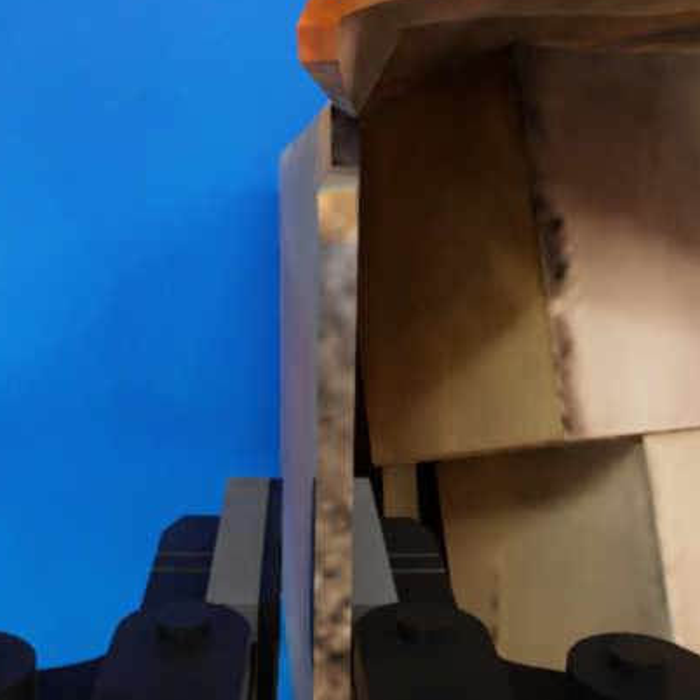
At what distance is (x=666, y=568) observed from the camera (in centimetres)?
15.0

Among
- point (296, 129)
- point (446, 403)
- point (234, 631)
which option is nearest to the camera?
point (234, 631)

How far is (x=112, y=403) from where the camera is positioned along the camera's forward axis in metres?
0.280

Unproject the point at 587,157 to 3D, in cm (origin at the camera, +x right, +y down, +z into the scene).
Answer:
(2.8, -2.3, 15.1)

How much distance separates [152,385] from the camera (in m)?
0.280

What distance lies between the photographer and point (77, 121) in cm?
27.0

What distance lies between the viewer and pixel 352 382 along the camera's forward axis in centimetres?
10.2

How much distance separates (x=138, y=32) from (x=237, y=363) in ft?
0.242

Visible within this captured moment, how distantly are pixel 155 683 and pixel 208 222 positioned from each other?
17.9cm

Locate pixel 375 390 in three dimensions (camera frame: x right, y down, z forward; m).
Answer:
(0.004, 0.006, 0.185)

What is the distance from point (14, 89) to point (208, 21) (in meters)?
0.043

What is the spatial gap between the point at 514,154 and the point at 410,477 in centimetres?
7.2

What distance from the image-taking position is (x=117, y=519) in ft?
0.934

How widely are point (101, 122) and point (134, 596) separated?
10.5 cm

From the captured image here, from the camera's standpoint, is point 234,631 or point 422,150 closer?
point 234,631

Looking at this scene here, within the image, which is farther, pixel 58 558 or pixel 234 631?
pixel 58 558

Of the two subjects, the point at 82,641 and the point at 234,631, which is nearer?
the point at 234,631

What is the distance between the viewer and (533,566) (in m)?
0.172

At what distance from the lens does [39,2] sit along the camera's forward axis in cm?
26.5

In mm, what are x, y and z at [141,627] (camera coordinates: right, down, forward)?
(-19, 25, 114)

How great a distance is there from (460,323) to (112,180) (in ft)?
0.431

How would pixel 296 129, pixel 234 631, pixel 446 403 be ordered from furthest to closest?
pixel 296 129
pixel 446 403
pixel 234 631

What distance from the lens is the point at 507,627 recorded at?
0.179 m
